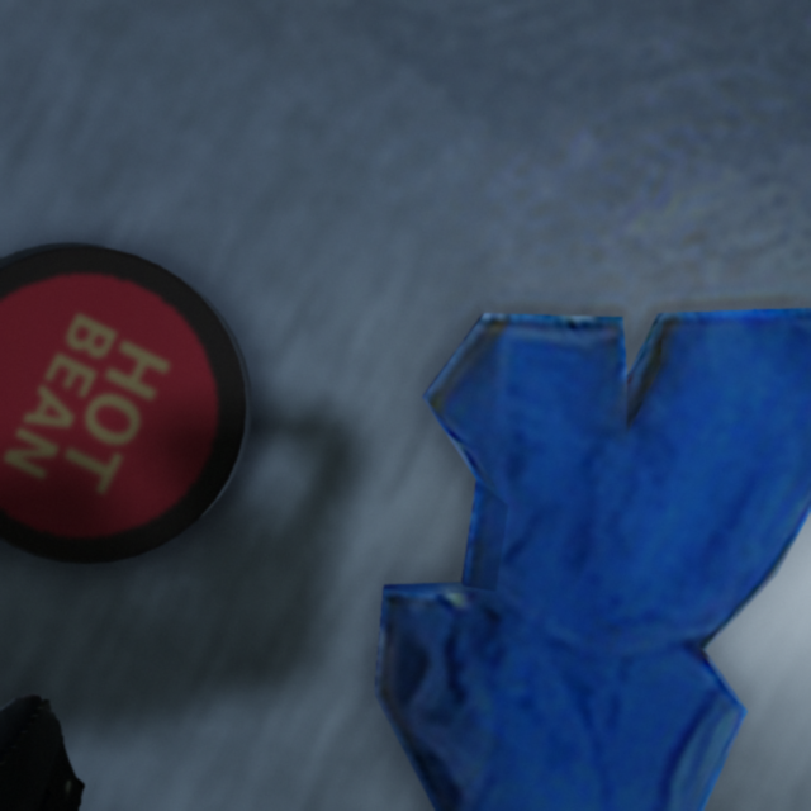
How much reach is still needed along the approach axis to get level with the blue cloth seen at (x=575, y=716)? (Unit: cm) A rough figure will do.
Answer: Approx. 6 cm.
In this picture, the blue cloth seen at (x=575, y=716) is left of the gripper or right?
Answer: Looks like right.
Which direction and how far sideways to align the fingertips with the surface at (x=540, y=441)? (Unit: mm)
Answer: Looks like 28 mm right.
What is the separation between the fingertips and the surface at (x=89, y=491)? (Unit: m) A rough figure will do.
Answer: Looks like 0.12 m.
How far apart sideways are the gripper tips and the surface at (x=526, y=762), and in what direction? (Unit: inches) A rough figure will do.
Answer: Roughly 1 in right for the surface at (x=526, y=762).
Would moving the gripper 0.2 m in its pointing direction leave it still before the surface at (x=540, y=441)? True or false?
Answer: false
